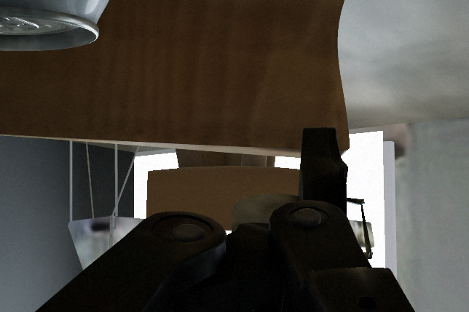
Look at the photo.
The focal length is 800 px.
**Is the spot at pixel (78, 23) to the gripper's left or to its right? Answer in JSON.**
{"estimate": "left"}

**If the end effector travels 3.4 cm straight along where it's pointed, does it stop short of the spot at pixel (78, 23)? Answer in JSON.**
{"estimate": true}

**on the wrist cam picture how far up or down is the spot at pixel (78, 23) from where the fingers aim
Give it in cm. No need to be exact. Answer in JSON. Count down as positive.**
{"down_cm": -1}

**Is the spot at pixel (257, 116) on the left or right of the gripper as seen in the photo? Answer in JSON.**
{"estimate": "left"}

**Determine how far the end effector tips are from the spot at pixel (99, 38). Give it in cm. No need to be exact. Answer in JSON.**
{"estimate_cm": 32}

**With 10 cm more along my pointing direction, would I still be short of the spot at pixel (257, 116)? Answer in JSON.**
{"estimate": true}

